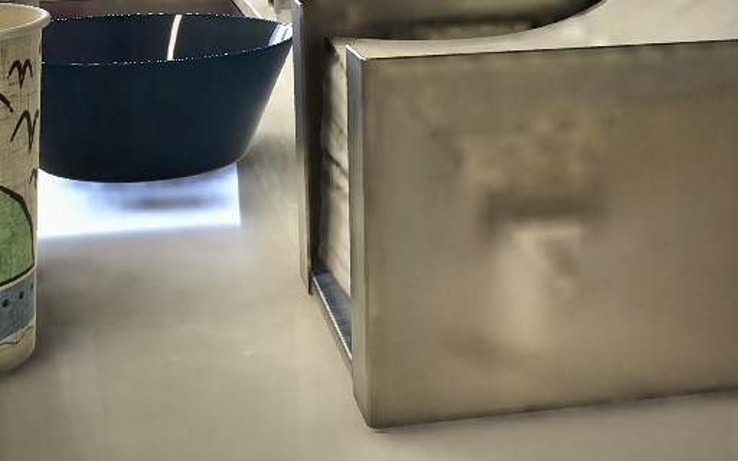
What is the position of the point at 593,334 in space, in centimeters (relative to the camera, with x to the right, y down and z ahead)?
(6.7, 3.1, 36.1)

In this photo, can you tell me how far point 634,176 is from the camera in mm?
348

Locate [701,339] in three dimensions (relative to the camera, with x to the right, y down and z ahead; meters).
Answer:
(0.102, 0.033, 0.369)

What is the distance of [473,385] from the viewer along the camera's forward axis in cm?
35.8

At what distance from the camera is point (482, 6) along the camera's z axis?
46.6 cm

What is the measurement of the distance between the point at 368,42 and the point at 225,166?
0.675 ft

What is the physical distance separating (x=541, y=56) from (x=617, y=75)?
0.024 m

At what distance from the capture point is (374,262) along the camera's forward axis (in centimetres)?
34.0

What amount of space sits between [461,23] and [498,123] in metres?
0.141

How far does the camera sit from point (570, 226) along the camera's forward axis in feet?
1.143

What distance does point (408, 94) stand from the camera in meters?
0.327

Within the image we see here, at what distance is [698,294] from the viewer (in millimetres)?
364

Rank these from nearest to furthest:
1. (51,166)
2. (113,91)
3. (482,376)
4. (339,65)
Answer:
(482,376), (339,65), (113,91), (51,166)

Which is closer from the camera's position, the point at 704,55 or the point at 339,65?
the point at 704,55

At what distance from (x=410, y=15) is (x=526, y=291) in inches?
5.96

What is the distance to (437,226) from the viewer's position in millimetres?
340

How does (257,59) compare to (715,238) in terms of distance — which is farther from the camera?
(257,59)
